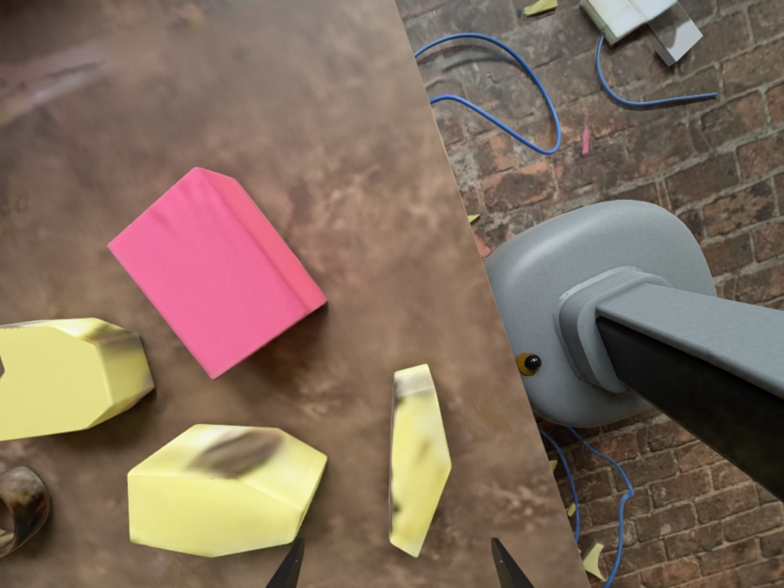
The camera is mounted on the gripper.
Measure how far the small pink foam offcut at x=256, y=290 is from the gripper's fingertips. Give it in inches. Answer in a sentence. The distance separating the small pink foam offcut at x=256, y=290 from the fingertips is 5.0in.
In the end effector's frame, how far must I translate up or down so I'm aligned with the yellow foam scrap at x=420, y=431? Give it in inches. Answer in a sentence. The up/down offset of the yellow foam scrap at x=420, y=431 from the tool axis, in the gripper frame, is 0.4in up.
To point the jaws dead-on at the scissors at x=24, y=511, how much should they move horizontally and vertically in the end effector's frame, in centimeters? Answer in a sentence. Aligning the claw with the scissors at x=24, y=511 in the tool frame takes 24.3cm left and 5.4cm down.
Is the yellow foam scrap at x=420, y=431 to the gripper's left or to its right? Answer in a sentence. With respect to the fingers, the yellow foam scrap at x=420, y=431 is located on the right.
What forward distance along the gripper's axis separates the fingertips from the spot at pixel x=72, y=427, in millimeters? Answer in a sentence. The axial distance from the jaws to the spot at pixel x=72, y=427 is 55mm.
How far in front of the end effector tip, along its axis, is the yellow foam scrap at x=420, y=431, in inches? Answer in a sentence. Measured along the approach axis, the fingertips are short of the yellow foam scrap at x=420, y=431 by 2.2in.
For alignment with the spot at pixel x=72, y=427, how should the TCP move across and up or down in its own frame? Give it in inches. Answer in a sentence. The in-plane displacement from the gripper axis to the spot at pixel x=72, y=427 amounts to 7.4in left and 0.5in up.
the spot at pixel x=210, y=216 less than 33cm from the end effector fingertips Yes.
